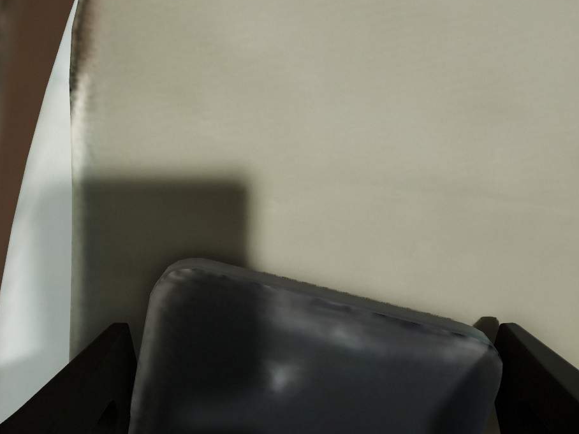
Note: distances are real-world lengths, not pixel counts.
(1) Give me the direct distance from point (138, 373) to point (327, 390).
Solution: 3.8cm
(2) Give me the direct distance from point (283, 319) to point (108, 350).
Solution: 3.3cm
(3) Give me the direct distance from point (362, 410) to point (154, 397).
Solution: 4.2cm
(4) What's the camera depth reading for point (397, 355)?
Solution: 11.0cm
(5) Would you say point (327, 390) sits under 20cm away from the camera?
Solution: yes
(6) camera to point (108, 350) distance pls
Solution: 9.9cm
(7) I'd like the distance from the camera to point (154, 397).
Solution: 11.2cm
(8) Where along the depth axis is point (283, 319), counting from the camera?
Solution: 10.9cm
